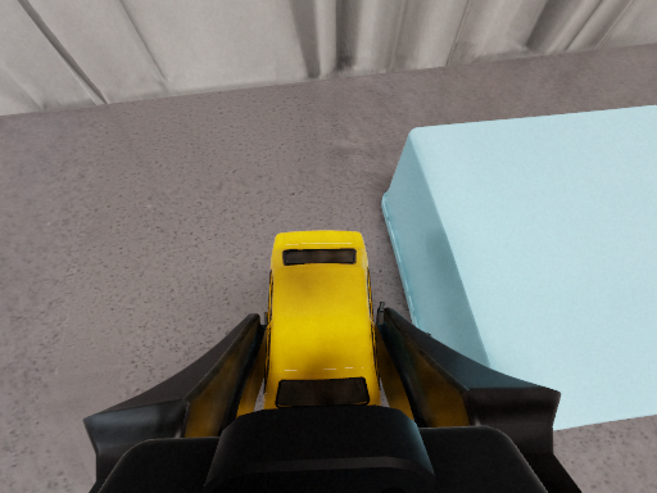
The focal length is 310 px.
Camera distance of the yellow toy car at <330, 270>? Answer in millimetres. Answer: 121 mm
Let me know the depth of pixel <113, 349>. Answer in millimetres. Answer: 275 mm
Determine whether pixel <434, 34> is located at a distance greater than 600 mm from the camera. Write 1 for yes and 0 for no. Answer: 0
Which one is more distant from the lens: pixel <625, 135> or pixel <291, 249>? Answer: pixel <625, 135>
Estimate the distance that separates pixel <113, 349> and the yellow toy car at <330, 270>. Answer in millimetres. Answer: 259 mm
